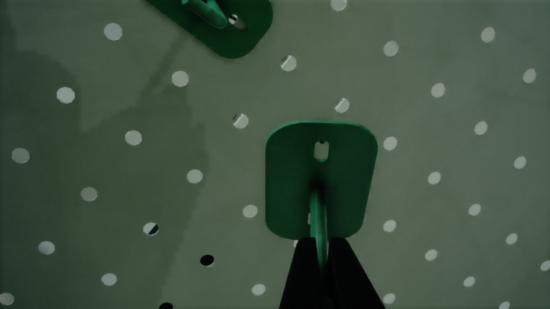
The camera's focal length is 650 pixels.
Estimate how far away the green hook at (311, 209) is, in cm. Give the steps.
Physical span ≈ 2.5 cm
Edges: (265, 200), (363, 220)
Apparent span = √((363 - 265)² + (220 - 200)²) = 100 px
Depth = focal length · physical span / apparent span = 650 · 2.5 / 100 = 16.2 cm
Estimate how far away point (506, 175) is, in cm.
26.0
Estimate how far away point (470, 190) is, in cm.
25.9
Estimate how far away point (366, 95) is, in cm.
23.1
